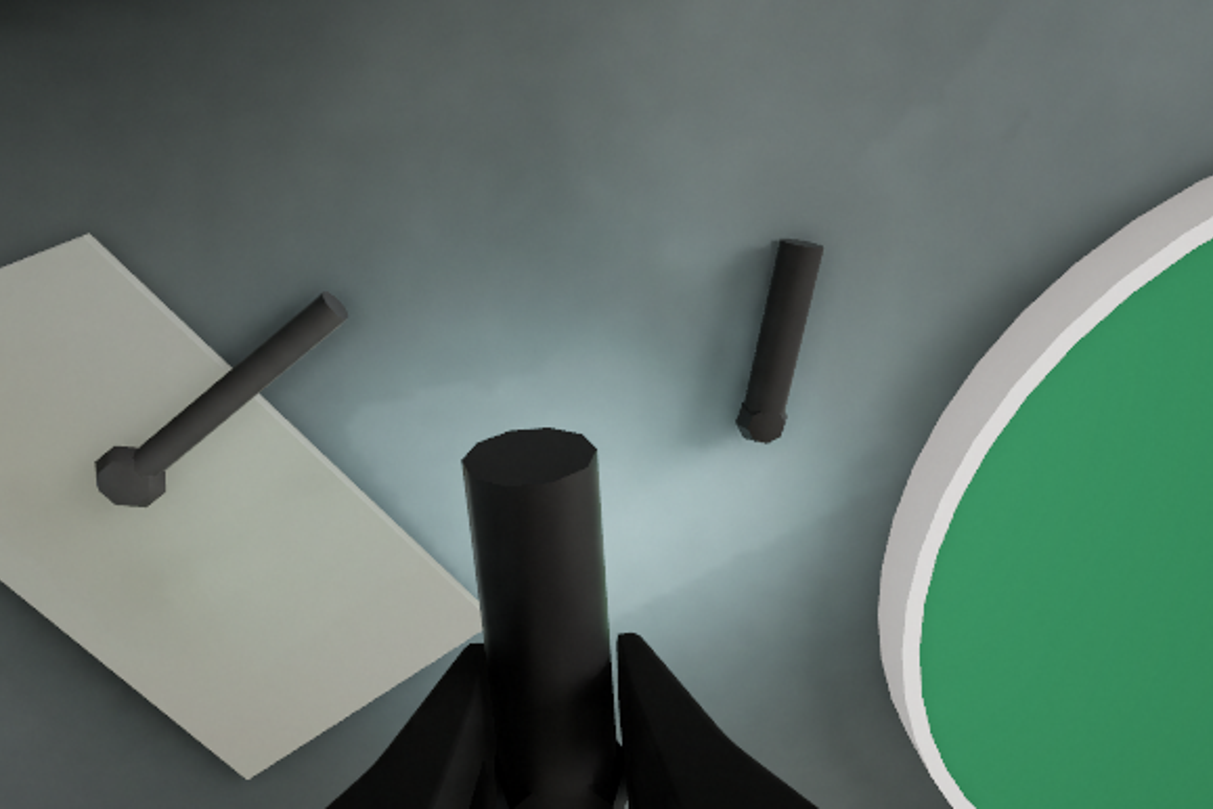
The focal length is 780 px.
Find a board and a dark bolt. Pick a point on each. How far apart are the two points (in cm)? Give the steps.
Board: pixel (269, 525), depth ≈ 31.2 cm
Dark bolt: pixel (769, 355), depth ≈ 28.3 cm
Difference across the image ≈ 20.4 cm
Depth difference = 31.2 - 28.3 = 2.9 cm
Total distance = √(difference across the image² + depth difference²) = √(20.4² + 2.9²) = 20.6 cm
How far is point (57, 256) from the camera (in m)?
0.273
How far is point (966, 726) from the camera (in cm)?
33.9
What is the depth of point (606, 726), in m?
0.099
